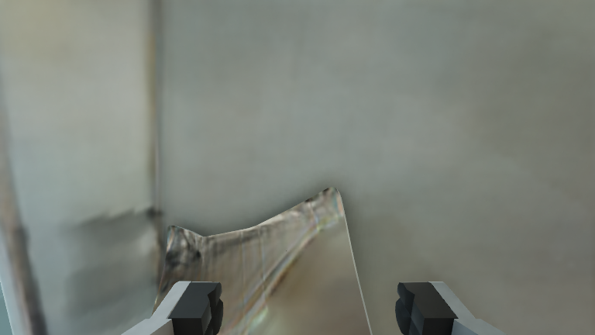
Operator: The point at (91,80) or the point at (333,58): which one is nearer the fingertips?
Robot: The point at (333,58).
Operator: Does the TCP fall short of the point at (472,27) after 80 millimetres along its heading? Return a boolean.
Robot: False
Operator: If the end effector should aim straight at the point at (472,27), what in-plane move is needed?
Robot: 67 millimetres right, then 99 millimetres up.
